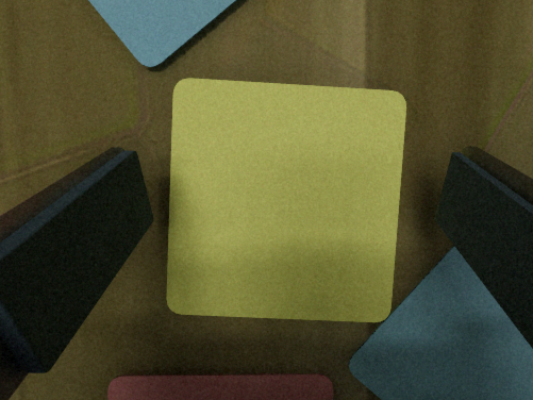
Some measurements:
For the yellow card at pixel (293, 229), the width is 7.6 cm.
